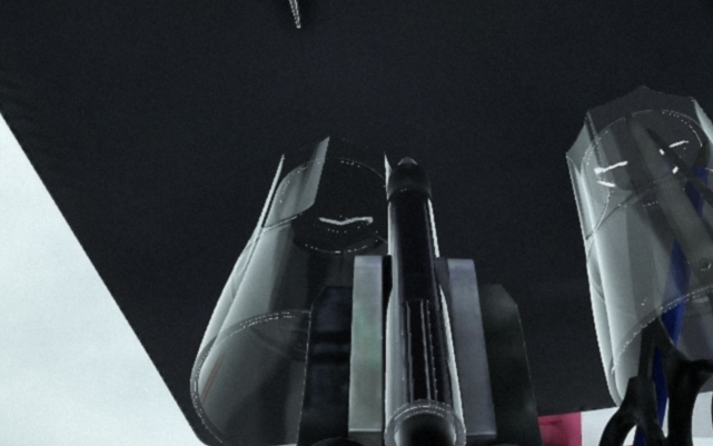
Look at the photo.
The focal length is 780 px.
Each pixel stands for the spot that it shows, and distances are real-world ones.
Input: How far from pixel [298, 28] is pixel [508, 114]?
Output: 9.4 centimetres.
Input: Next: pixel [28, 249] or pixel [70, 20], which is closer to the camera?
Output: Pixel [70, 20].
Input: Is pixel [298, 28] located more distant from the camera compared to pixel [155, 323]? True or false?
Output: False.
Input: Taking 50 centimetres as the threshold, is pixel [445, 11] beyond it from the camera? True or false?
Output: False.
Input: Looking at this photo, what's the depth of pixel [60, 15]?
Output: 30.0 centimetres.
